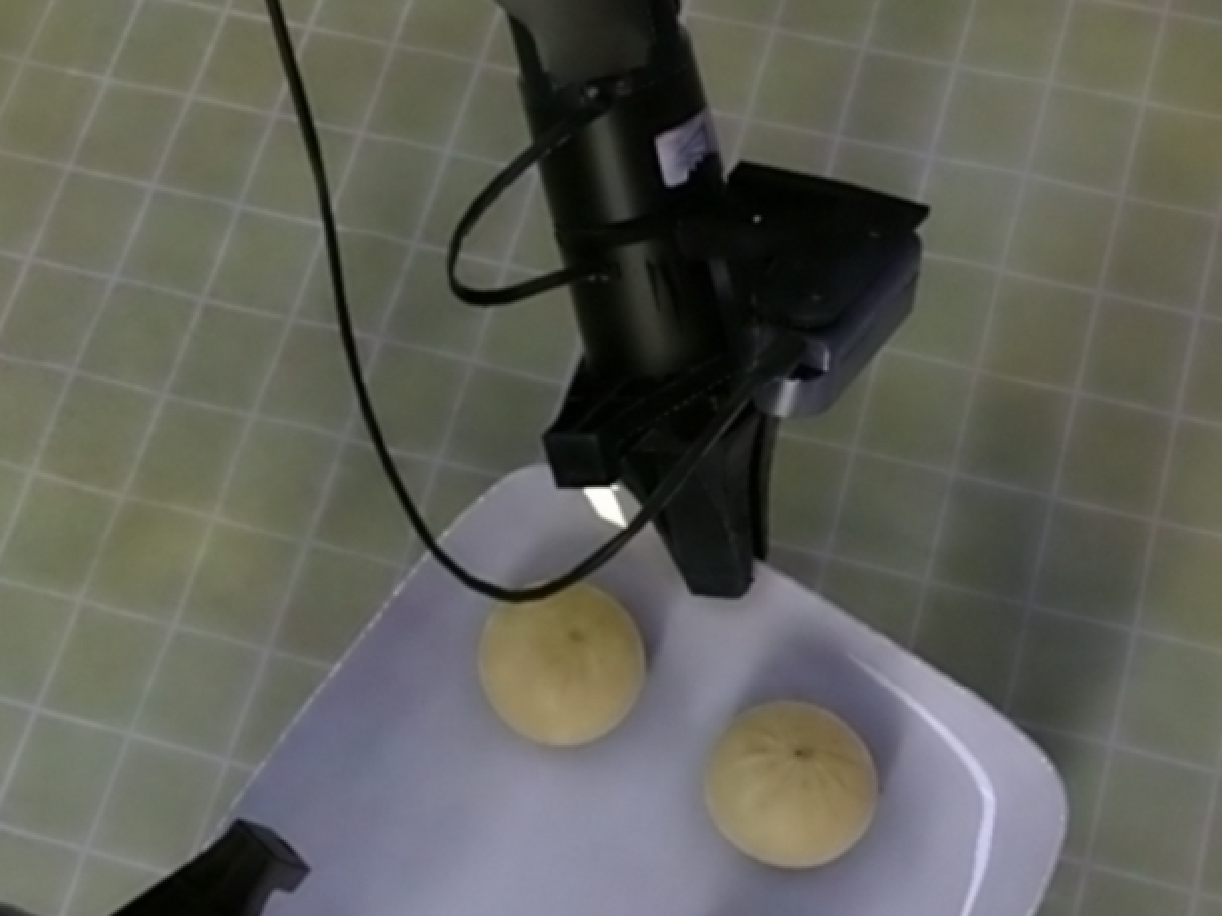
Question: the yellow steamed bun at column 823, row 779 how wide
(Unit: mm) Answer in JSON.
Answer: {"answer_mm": 54}

